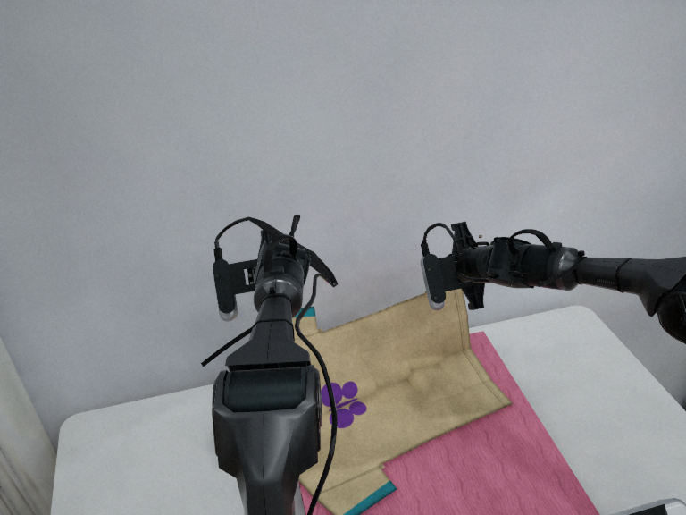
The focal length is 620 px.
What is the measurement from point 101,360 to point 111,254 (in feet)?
0.83

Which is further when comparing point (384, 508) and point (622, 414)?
point (622, 414)

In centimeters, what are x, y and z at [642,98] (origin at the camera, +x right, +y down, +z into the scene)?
(58.9, -31.2, 122.1)

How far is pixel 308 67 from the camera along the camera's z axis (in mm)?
1002

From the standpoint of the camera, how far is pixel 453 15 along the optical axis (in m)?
1.02

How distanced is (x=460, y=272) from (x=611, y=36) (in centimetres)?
53.9

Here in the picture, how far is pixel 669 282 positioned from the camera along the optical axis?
2.240ft

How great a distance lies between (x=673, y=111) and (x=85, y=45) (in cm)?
110.2

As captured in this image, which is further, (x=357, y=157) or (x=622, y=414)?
(x=622, y=414)

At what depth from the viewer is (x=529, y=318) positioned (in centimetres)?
145.7

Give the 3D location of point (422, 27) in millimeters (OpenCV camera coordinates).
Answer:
(129, -376, 1016)

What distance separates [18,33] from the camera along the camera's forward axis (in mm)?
862

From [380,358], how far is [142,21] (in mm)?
704

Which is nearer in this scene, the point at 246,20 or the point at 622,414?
the point at 246,20

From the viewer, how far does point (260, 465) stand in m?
0.53

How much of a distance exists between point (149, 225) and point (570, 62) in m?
0.81

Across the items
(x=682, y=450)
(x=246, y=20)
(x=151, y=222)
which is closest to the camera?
(x=246, y=20)

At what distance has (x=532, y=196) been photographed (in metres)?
1.29

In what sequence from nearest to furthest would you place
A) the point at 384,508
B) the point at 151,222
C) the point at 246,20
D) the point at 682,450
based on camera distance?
the point at 246,20 < the point at 384,508 < the point at 151,222 < the point at 682,450

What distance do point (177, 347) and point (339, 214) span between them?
428mm

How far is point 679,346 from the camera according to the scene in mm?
1750

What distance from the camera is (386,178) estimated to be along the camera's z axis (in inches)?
45.78

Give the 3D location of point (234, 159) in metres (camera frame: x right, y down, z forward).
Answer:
(-0.185, -0.166, 1.057)
